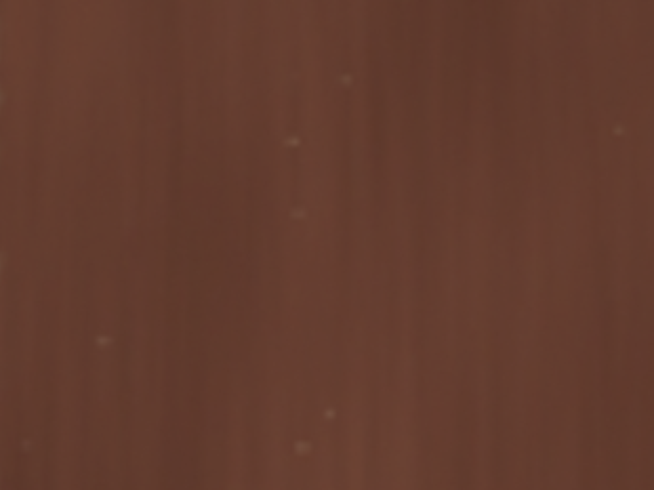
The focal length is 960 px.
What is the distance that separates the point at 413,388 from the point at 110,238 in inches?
1.01

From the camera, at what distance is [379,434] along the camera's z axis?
70 millimetres

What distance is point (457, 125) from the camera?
0.073 m

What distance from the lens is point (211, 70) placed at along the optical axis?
0.246 ft

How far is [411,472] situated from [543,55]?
0.032 metres

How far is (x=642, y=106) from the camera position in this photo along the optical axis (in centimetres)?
7.2

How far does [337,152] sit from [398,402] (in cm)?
1.9

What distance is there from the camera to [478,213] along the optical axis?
7.2 centimetres

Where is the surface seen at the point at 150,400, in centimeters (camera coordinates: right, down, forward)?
(-1.3, 1.2, 7.2)

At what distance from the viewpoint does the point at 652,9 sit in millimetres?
73

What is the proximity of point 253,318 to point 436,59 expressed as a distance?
0.024 metres

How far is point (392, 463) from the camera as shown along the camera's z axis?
0.070 meters

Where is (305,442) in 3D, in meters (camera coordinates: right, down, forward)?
(-0.002, 0.015, 0.071)

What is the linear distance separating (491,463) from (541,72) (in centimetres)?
2.9

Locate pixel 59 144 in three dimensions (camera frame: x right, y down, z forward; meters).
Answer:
(-0.021, -0.008, 0.075)

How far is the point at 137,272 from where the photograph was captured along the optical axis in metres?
0.073

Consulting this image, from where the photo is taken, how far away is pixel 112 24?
7.6 cm
